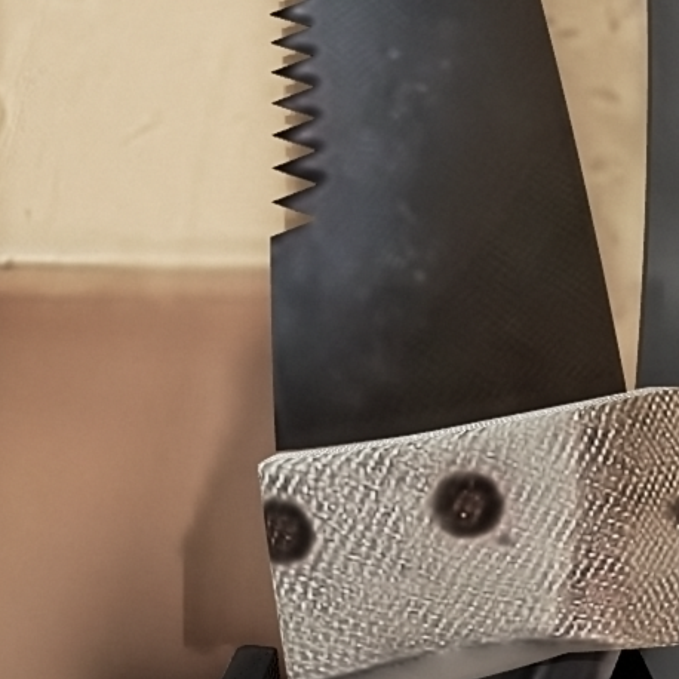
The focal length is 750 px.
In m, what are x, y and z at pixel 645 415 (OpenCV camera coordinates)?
(0.049, 0.014, 0.114)

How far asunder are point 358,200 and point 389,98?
2.1 centimetres

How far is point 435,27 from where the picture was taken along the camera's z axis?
0.456ft

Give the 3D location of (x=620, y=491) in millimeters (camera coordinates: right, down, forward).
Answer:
(44, 26, 113)

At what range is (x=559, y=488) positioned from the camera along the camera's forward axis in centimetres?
11.4

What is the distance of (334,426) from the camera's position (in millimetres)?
136

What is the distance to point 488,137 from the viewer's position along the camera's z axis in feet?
0.448

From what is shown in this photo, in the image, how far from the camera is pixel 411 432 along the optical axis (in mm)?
134

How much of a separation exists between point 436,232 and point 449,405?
3.2 centimetres

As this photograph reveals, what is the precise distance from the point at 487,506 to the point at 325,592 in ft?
0.096

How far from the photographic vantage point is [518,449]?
116 mm

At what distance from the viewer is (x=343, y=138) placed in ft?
0.456

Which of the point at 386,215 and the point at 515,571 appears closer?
the point at 515,571

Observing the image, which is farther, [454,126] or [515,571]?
[454,126]

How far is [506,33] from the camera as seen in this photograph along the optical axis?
0.452 ft
